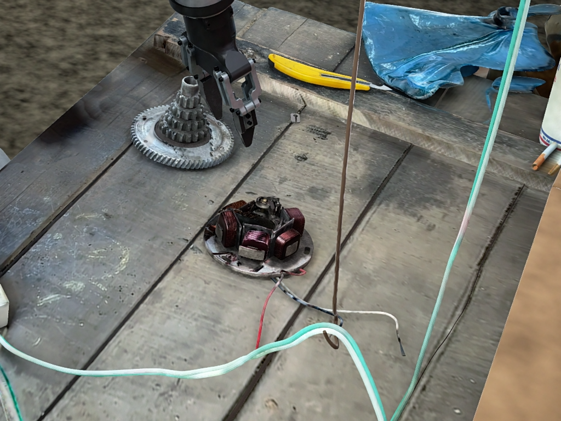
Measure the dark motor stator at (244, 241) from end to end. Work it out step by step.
Physical size: about 11.0 cm
Edge pixels: (206, 249), (305, 230)
Size in the image = sqrt((305 - 206)^2 + (249 - 230)^2) = 101 px
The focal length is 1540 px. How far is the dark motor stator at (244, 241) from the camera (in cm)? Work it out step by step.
Distance = focal length * physical size / size in the image = 1540 * 11.0 / 101 = 167.7 cm
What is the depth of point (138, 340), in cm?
150.2
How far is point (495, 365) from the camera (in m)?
0.76
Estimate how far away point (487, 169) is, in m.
1.85
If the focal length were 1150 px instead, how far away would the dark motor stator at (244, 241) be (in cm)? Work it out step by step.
Distance = focal length * physical size / size in the image = 1150 * 11.0 / 101 = 125.2 cm
